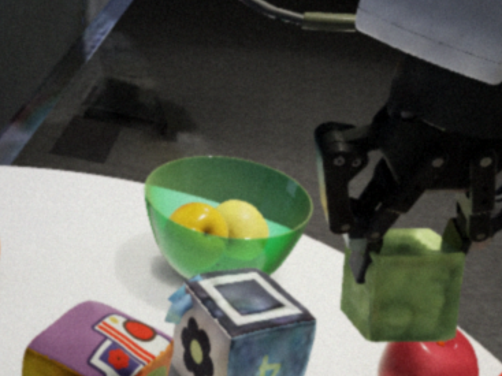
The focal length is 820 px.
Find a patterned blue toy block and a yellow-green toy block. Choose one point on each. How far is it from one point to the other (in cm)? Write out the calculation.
Patterned blue toy block: pixel (219, 356), depth ≈ 58.2 cm
Yellow-green toy block: pixel (417, 276), depth ≈ 46.4 cm
Difference in the image plane ≈ 11.7 cm
Depth difference = 58.2 - 46.4 = 11.8 cm
Distance = √(difference in the image plane² + depth difference²) = √(11.7² + 11.8²) = 16.6 cm
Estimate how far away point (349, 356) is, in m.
0.691
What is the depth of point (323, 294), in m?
0.767
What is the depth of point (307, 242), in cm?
84.6
